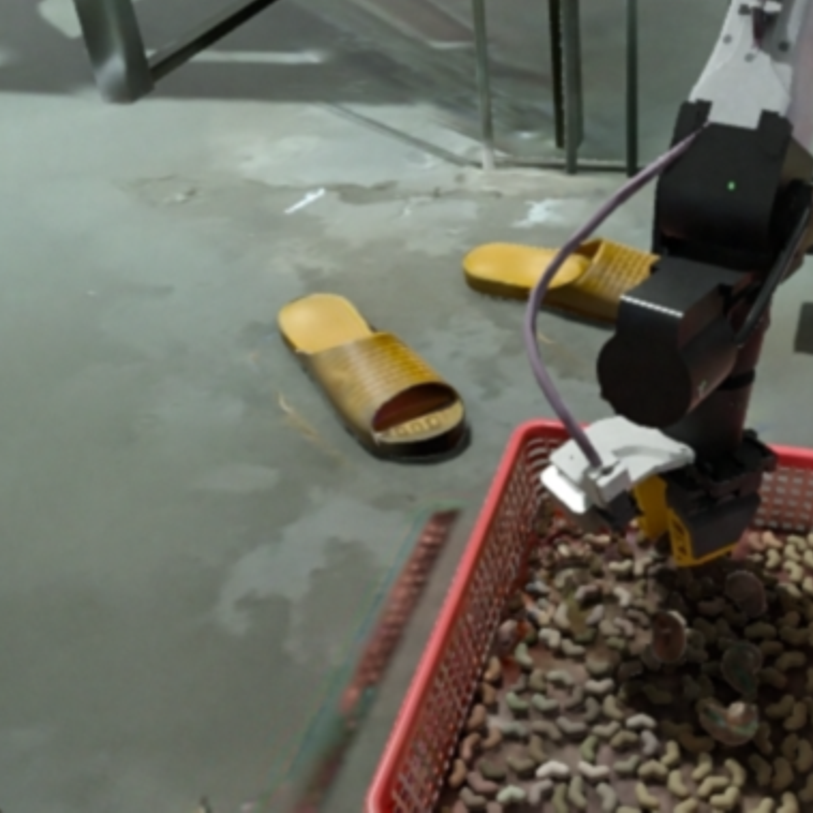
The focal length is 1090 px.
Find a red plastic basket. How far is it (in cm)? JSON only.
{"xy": [385, 792], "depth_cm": 57.5}
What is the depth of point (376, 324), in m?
1.08
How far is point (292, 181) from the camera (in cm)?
136.7
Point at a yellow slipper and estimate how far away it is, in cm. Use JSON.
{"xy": [378, 387], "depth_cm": 92.1}
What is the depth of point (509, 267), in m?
1.11
